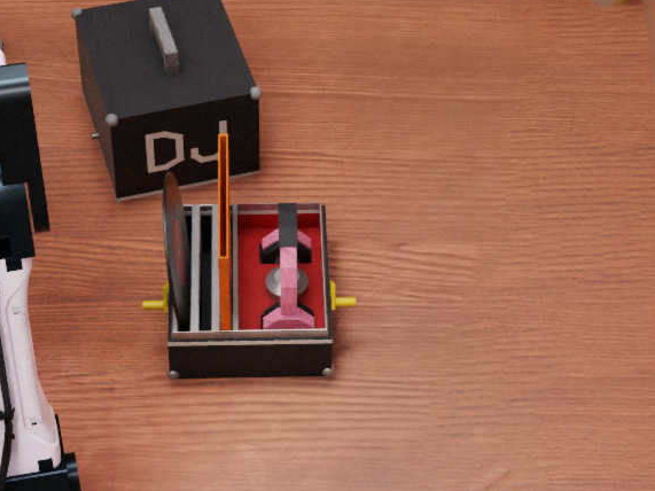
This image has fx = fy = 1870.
Estimate the distance between the camera and the headphones @ (295, 317).
Answer: 161 centimetres
From this vantage point, how far off is the record @ (178, 219)?
Answer: 164 centimetres
Can you tell how far the sleeve @ (227, 326) is from the camera?
Answer: 158 centimetres
How far is the spot at pixel (82, 431) from where the picture was taken?
Answer: 158 centimetres
